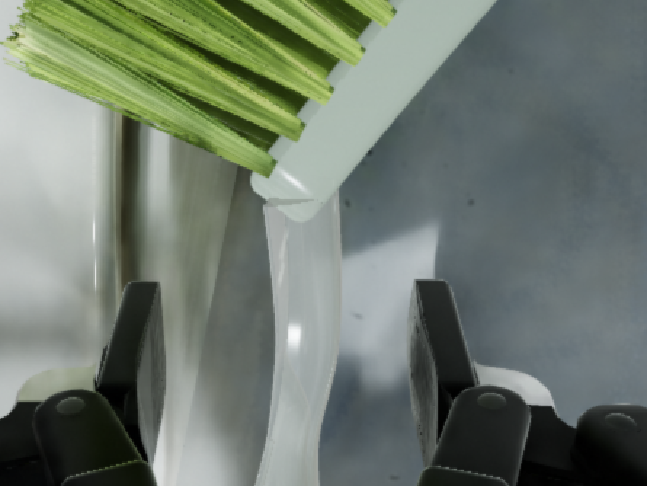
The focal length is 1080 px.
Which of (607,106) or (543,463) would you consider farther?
(607,106)

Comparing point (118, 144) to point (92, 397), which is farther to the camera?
point (118, 144)

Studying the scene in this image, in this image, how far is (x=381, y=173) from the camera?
0.21 m

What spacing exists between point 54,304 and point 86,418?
0.08 meters

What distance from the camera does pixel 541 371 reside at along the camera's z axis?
0.774 ft

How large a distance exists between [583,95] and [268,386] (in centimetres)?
8.9

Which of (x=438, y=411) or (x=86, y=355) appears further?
(x=86, y=355)

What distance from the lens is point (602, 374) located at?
0.24m

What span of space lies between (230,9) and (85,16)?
0.083 feet

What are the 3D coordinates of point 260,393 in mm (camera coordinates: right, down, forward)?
(-14, 33, 233)

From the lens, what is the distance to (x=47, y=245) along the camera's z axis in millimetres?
234

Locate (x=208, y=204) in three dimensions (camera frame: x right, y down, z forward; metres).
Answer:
(-0.024, -0.008, 0.224)

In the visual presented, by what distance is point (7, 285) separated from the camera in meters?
0.24

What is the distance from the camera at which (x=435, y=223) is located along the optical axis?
0.22 metres

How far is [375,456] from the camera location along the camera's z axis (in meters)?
0.24

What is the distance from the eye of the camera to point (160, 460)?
0.813 feet
